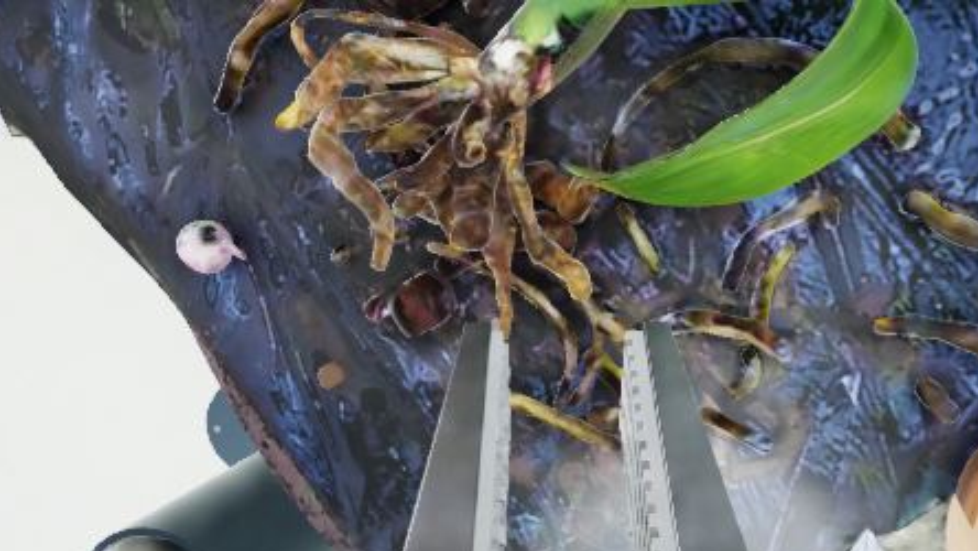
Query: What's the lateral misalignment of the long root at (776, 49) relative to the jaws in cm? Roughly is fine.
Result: 7 cm to the right
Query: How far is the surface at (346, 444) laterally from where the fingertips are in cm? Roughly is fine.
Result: 9 cm to the left
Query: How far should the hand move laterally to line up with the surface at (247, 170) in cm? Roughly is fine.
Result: 12 cm to the left
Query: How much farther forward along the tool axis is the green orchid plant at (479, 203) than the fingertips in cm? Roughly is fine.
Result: 13 cm
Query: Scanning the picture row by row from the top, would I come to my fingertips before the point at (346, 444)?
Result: yes
